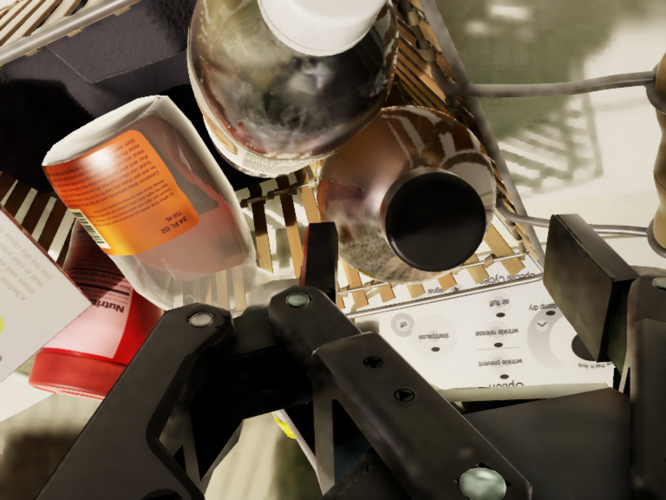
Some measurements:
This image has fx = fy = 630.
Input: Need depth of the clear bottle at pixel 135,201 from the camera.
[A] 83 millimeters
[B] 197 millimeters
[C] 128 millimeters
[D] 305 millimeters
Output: D
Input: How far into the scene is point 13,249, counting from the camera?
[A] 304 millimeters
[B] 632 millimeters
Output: A
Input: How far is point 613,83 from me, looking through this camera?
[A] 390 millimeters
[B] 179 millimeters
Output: B
